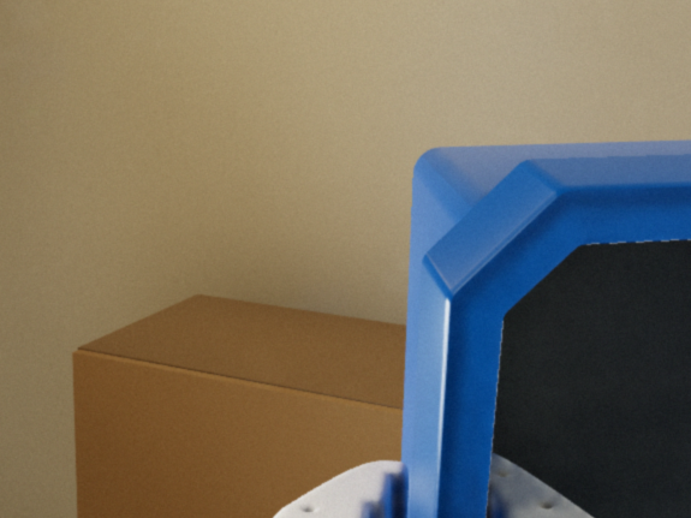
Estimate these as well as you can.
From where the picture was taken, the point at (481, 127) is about 1.7 m away.
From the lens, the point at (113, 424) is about 1.5 m away.
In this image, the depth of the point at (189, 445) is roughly 1.5 m.
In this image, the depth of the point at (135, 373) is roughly 1.5 m.
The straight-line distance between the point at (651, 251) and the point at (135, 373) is 1.4 m.
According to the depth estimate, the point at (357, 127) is 1.7 m from the camera.
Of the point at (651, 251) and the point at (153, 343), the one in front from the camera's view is the point at (651, 251).
